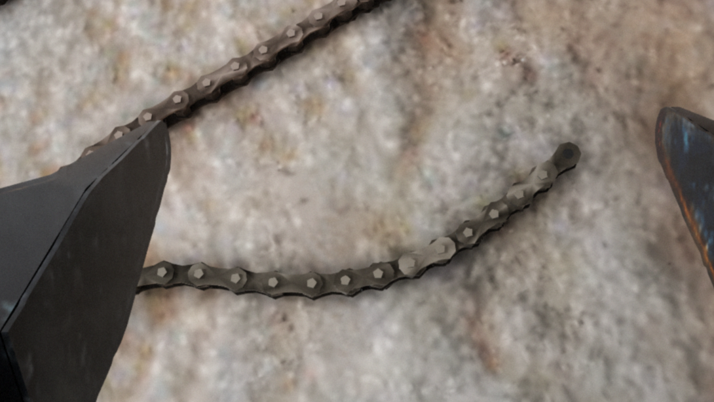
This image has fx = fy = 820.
1. what is distance of the dark metal bicycle chain located at column 170, row 276 to the camera
a) 0.280 metres
b) 0.146 metres
c) 0.076 metres
a
2. Checking: how far is the spot at column 303, row 70 from my camera right now?
a) 0.180 metres
b) 0.549 metres
c) 0.315 metres
c
3. How far back from the lens is the spot at column 707, row 370?
a) 0.266 metres
b) 0.486 metres
a
4. The spot at column 523, row 264 — depth?
a) 0.283 metres
b) 0.133 metres
a
5. Please tell me the depth of the spot at column 587, row 223 as seen from the camera.
a) 0.125 metres
b) 0.189 metres
c) 0.286 metres
d) 0.082 metres
c
6. What's the z-distance of the spot at column 537, row 349 from the camera?
a) 0.272 metres
b) 0.173 metres
a
7. So how far away from us is the spot at column 486, row 89 in this picture?
a) 0.607 metres
b) 0.155 metres
c) 0.307 metres
c
8. From the camera's point of view, is the spot at column 407, row 319 more than 0.1 metres away?
a) Yes
b) No
a
